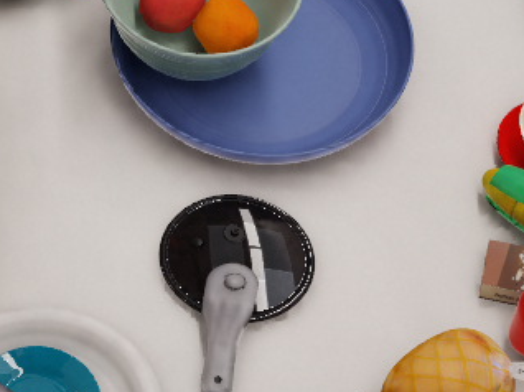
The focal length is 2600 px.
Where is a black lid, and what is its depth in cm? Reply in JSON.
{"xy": [231, 284], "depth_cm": 199.9}
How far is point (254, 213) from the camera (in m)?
2.058
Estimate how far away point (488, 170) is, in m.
2.066
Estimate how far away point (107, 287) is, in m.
2.019
